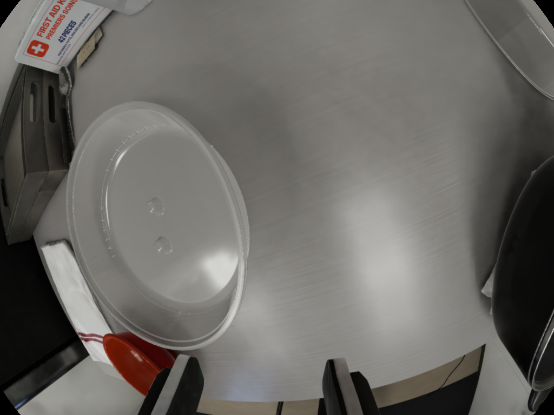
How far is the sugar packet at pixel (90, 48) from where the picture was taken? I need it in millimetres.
That's 222mm.

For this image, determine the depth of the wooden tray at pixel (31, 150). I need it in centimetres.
It's about 20.4cm away.

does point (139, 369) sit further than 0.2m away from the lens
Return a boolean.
true

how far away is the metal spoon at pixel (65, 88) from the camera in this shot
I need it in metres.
It's roughly 0.251m from the lens.

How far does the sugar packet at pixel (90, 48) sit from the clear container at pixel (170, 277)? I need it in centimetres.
roughly 39.9cm

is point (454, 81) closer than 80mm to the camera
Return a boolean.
false

